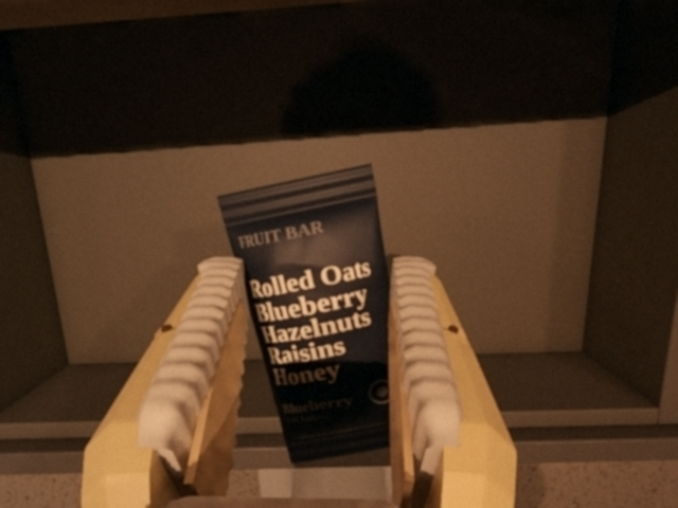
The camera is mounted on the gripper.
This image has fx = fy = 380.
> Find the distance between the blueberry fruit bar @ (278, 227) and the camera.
That's 5.8 inches.
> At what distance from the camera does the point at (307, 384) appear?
6.2 inches, roughly.
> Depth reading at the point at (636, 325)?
Maybe 11.6 inches.
